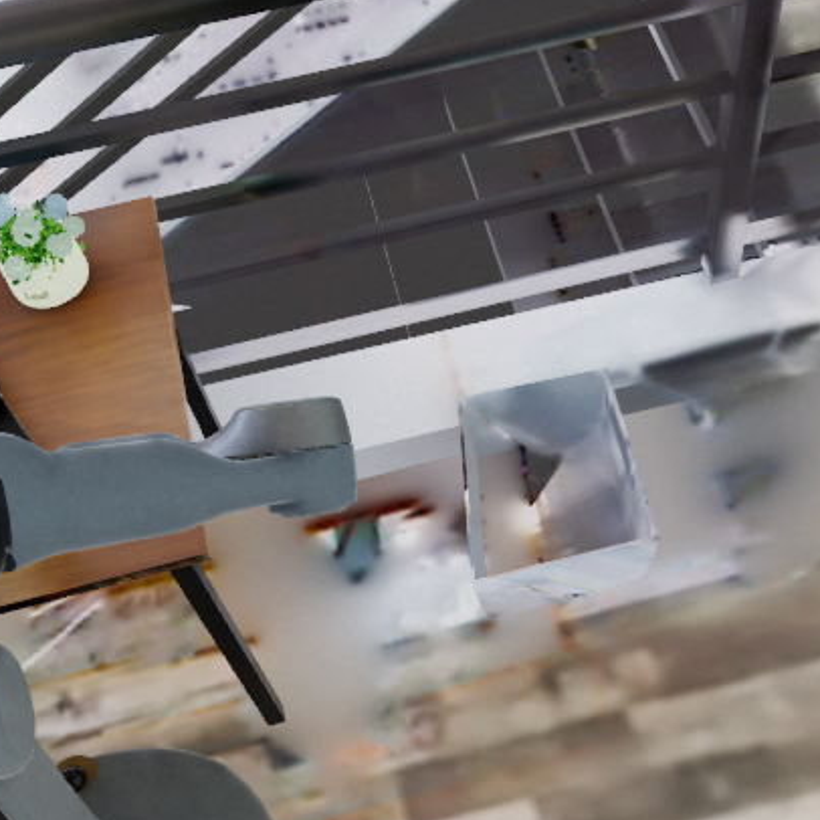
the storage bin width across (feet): 1.0
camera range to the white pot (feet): 5.7
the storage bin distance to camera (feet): 8.1
